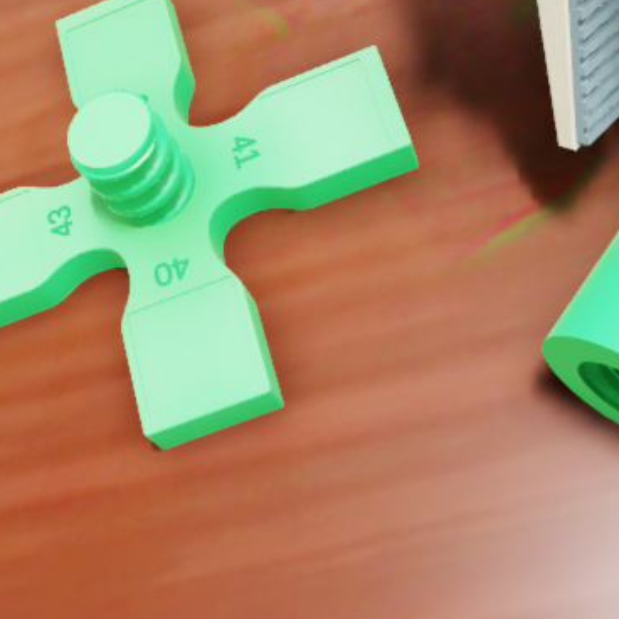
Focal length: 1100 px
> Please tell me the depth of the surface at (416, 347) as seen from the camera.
26.2 cm
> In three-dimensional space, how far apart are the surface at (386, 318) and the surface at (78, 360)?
8.1 cm
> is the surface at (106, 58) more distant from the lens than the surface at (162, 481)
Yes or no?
yes
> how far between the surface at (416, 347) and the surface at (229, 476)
5.4 cm
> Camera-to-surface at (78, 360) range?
28.5 cm
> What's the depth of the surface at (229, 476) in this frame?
26.1 cm
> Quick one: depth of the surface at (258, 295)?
28.0 cm
